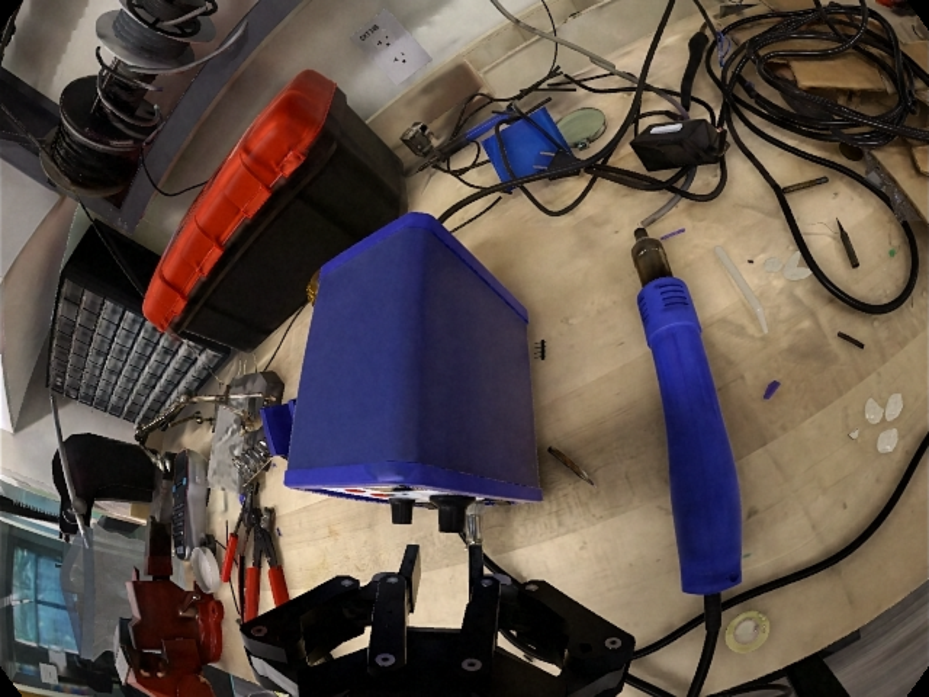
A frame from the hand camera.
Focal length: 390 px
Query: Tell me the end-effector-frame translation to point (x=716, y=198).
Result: right: 211 mm; up: 237 mm; forward: 48 mm
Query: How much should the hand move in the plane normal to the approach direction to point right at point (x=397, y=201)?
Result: left: 75 mm; up: 315 mm
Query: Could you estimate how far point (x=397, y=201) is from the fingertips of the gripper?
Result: 416 mm
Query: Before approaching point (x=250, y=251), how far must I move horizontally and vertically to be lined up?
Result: left: 266 mm; up: 251 mm
